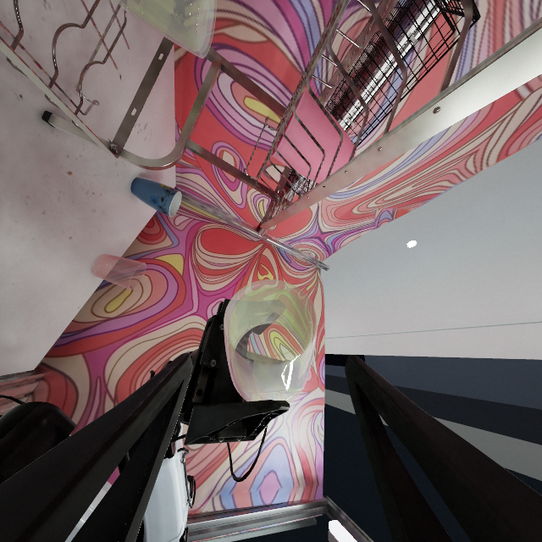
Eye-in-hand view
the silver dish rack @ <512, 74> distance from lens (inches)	2
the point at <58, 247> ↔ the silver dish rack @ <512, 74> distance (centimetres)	54
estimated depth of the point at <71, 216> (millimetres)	303
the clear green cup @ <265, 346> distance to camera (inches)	4
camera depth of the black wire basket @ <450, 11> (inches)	10
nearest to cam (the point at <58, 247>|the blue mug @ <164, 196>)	point at <58, 247>
